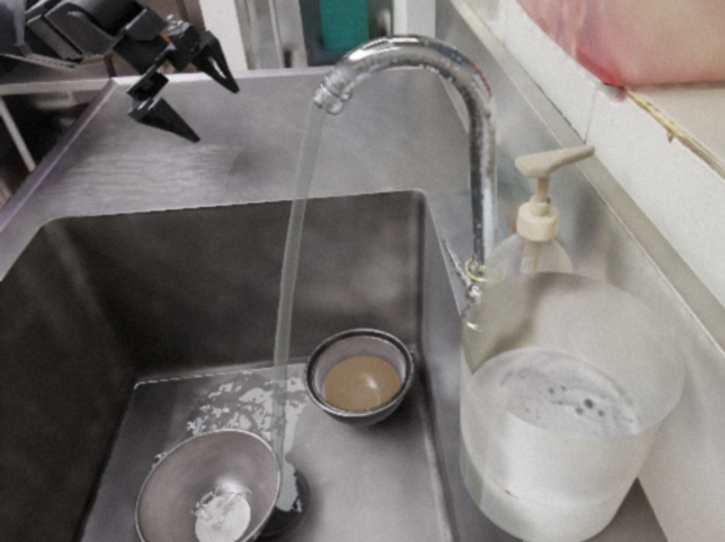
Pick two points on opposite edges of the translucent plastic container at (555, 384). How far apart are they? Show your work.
Real size ~ 13.8 cm
Edge pixels: (460, 409), (673, 409)
Size in pixels = 673 - 460 = 213 px
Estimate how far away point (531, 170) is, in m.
0.37
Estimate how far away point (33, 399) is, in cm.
65.0
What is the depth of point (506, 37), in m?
0.74
